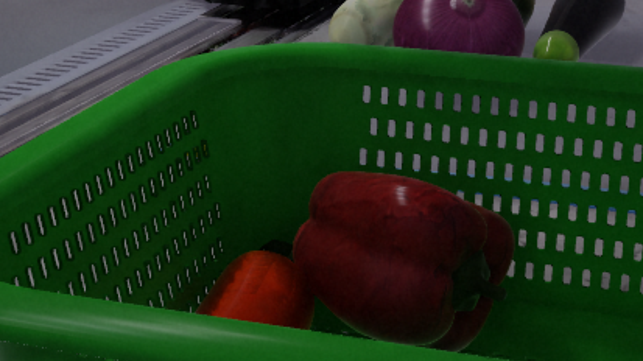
Question: The dark eggplant at <589, 0> and the green plastic basket at <45, 353>: distance? No need to be exact. Say it as you would aloud.
Answer: sixty-one centimetres

Question: Which of the red bell pepper at <430, 277> or the green plastic basket at <45, 353> is the shorter distance from the camera?
Answer: the green plastic basket

Question: Distance of the red bell pepper at <430, 277> relative to the point at <470, 95>? No need to be exact. Say it as you would aloud.
Answer: nine centimetres

Question: distance camera the dark eggplant at <589, 0>
No need to be exact. Say it as you would aloud.
Answer: eighty-seven centimetres

Question: What's the distance from my viewpoint to the point at <184, 324>? No need to be exact. Say it as you would aloud.
Answer: thirty centimetres

